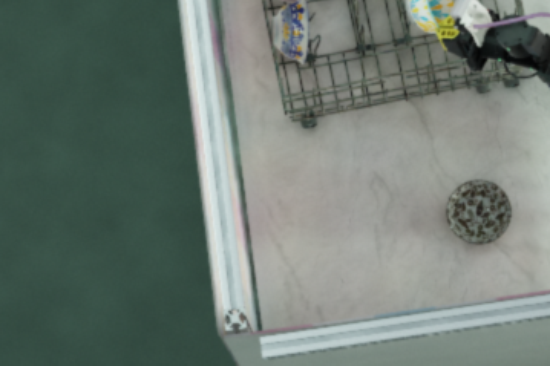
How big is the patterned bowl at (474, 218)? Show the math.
True size ≈ 11.7 cm
Edges: (456, 234), (502, 189)
Size in pixels = √((502 − 456)² + (234 − 189)²) = 64 px
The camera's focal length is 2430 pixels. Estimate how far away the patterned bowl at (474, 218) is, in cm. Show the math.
Depth = focal length × true size ÷ size in pixels = 2430 × 11.7 ÷ 64 = 444.2 cm
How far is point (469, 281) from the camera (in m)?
4.400
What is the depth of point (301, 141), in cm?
446.8
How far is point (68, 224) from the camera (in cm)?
517.8
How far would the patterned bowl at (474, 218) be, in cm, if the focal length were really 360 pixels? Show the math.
Depth = focal length × true size ÷ size in pixels = 360 × 11.7 ÷ 64 = 65.8 cm
